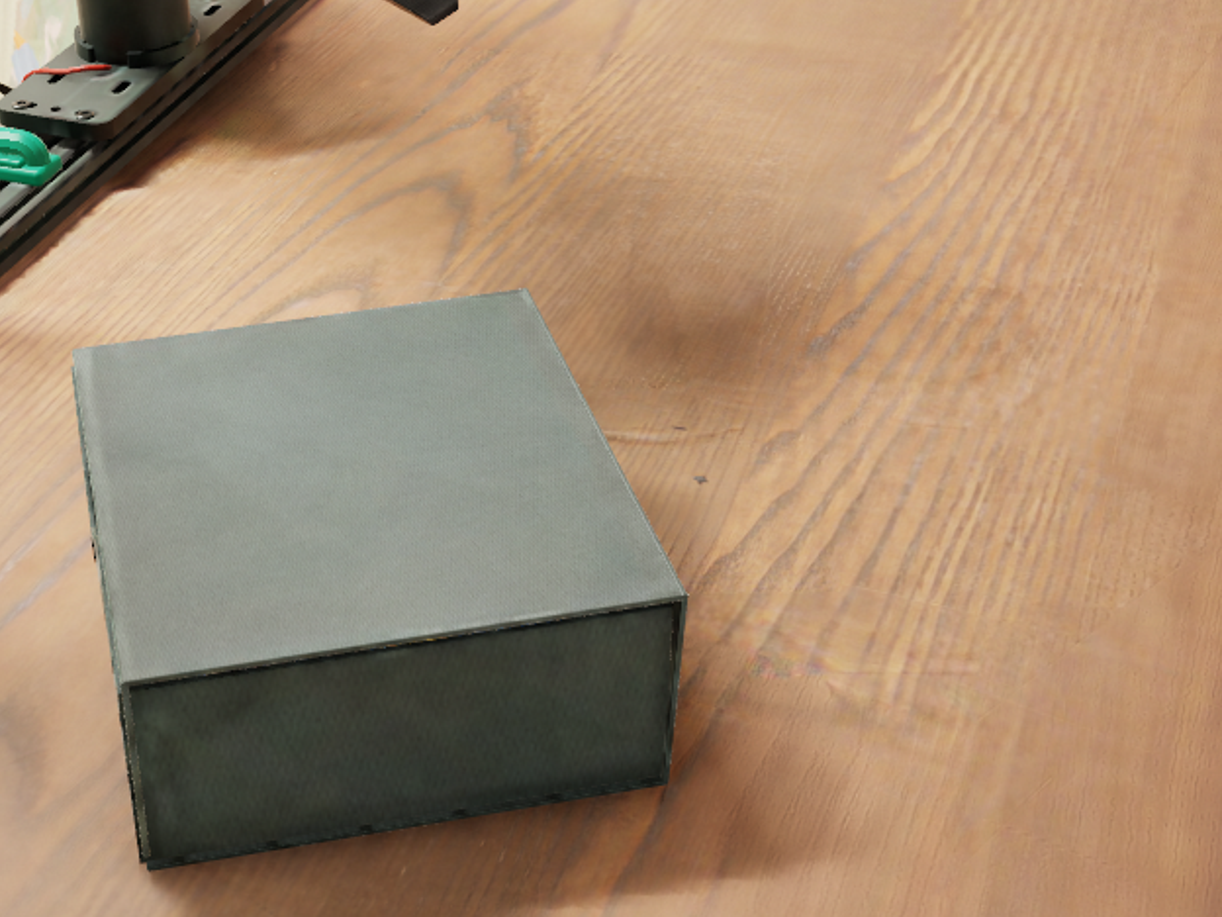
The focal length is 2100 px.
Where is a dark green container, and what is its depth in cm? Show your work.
Position in the image: (216, 535)
Endpoints: (104, 611), (652, 528)
Apparent size = √((652 - 104)² + (611 - 528)²) = 554 px
Real size ≈ 18.4 cm
Distance from the camera = focal length · real size / apparent size = 2100 · 18.4 / 554 = 69.7 cm
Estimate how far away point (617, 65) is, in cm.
121.3
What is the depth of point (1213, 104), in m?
1.14
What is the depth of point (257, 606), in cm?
67.9
